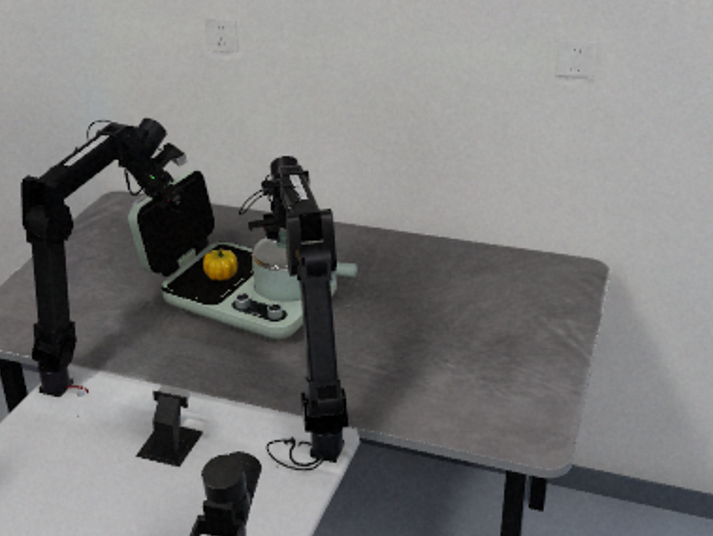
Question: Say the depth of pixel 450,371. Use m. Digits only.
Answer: 2.18

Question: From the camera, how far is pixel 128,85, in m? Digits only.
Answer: 2.71

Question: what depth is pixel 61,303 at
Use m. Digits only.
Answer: 2.03

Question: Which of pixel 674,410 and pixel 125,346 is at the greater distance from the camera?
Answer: pixel 674,410

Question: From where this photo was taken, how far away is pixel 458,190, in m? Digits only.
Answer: 2.58

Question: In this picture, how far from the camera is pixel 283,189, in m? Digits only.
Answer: 2.01

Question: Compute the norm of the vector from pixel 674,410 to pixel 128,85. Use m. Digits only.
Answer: 1.66

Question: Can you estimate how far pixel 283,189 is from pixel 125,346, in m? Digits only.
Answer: 0.56

